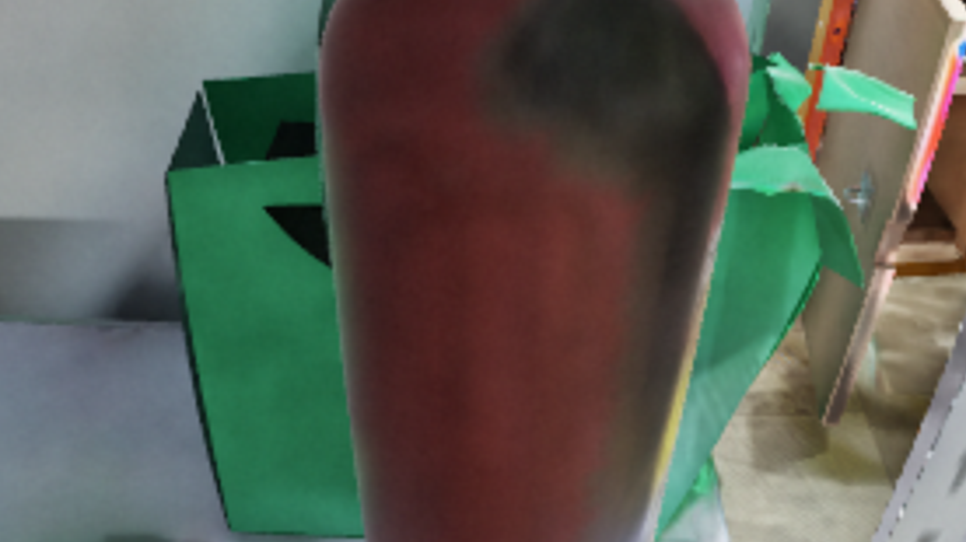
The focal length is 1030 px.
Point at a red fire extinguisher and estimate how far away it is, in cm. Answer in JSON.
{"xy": [582, 124], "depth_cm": 30.3}
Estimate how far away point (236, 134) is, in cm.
59.3
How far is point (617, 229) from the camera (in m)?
0.326
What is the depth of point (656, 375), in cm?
39.1
